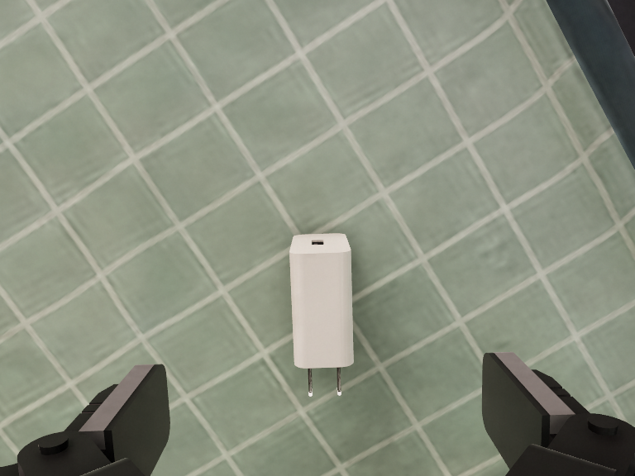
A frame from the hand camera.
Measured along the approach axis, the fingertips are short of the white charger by 7.1 cm.
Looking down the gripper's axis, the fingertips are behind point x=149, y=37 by 12.2 cm.
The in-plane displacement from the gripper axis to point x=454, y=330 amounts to 6.9 cm right and 2.7 cm down.
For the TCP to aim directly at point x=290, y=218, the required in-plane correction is 1.5 cm left and 3.2 cm up.
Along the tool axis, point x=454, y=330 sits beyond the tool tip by 12.3 cm.
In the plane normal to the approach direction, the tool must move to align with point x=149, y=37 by 8.1 cm left and 11.8 cm up.
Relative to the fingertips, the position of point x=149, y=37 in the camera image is higher.
